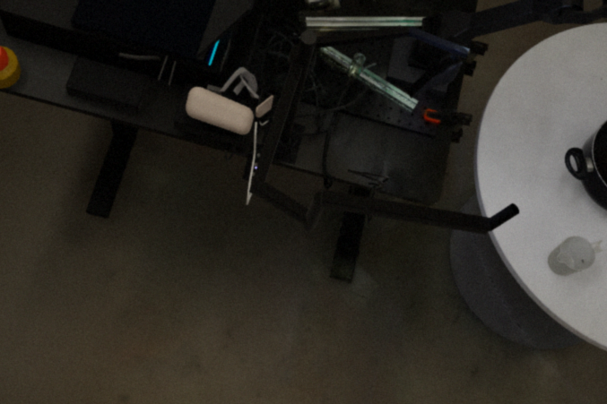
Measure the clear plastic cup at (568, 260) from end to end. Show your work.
Physical size ≈ 10.4 cm
Edges: (556, 274), (588, 241)
Size in the image = √((588 - 556)² + (274 - 241)²) = 46 px
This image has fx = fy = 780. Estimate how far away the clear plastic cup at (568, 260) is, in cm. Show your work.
Distance from the camera = focal length · physical size / size in the image = 780 · 10.4 / 46 = 176.3 cm
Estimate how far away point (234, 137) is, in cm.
166.4
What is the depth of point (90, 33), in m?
1.624
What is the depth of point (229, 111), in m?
1.564
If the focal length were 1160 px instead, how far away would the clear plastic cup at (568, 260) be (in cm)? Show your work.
Distance from the camera = focal length · physical size / size in the image = 1160 · 10.4 / 46 = 262.3 cm
